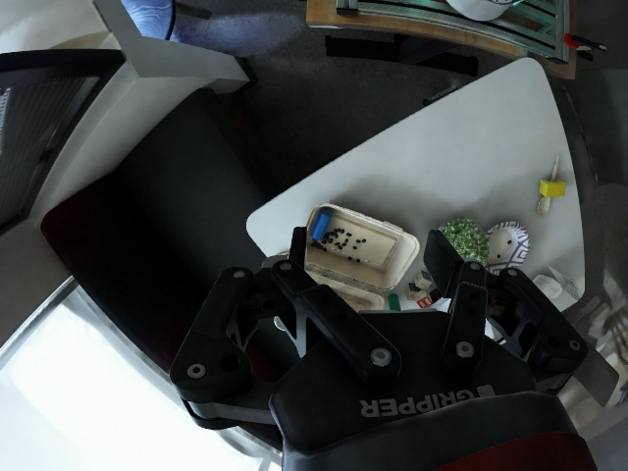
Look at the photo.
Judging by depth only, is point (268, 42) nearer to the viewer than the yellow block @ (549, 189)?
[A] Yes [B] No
[B]
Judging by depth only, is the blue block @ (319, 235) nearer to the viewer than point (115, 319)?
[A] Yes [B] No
[A]
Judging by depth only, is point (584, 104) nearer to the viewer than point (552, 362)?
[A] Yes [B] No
[B]
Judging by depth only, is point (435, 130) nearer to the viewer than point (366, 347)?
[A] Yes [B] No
[B]
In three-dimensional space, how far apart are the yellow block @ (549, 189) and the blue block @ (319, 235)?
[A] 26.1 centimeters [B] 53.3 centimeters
[B]
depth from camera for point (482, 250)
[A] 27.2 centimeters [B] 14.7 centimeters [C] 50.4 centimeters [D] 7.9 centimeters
[C]
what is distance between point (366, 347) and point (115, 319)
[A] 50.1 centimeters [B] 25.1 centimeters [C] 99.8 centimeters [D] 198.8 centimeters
[C]
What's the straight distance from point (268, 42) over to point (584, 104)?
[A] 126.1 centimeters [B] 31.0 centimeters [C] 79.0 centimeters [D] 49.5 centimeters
[A]
